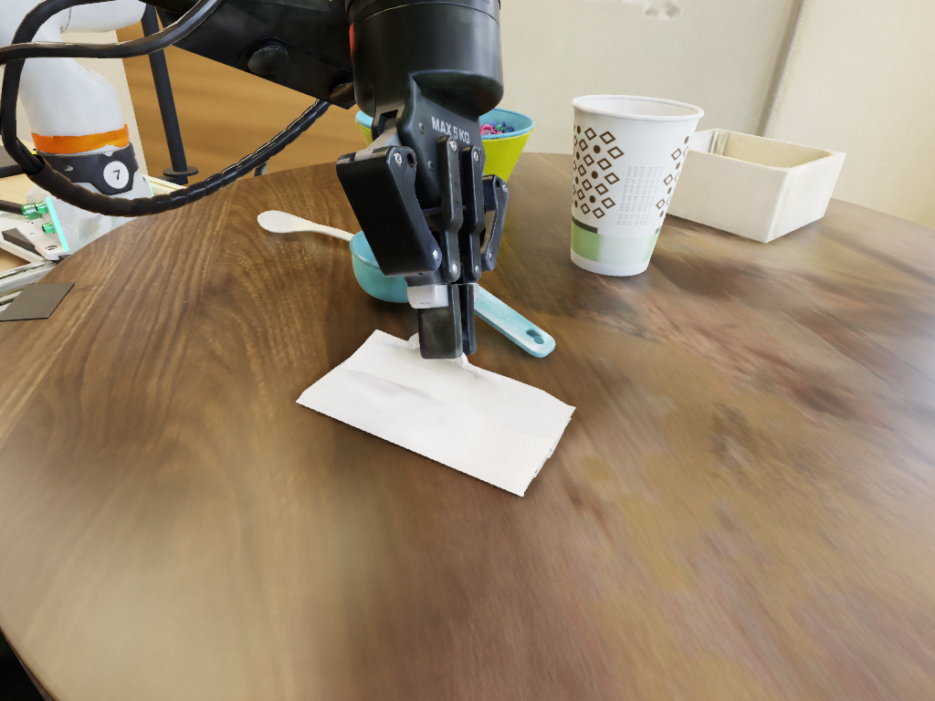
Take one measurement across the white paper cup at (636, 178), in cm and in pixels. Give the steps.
True size ≈ 13.3 cm
Edge pixels: (636, 273), (637, 96)
Size in pixels = √((637 − 636)² + (273 − 96)²) = 177 px
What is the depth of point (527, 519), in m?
0.23
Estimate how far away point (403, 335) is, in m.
0.35
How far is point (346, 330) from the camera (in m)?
0.35
